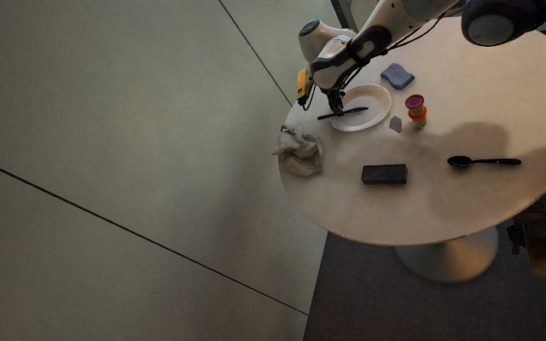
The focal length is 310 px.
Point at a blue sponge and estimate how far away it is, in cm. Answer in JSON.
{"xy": [397, 83], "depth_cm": 108.9}
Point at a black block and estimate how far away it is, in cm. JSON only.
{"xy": [398, 175], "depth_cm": 89.5}
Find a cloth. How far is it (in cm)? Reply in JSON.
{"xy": [301, 158], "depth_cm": 113.7}
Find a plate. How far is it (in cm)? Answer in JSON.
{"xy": [376, 104], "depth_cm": 111.3}
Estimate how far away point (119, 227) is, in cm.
96.6
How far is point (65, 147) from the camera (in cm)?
84.7
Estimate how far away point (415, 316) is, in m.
1.659
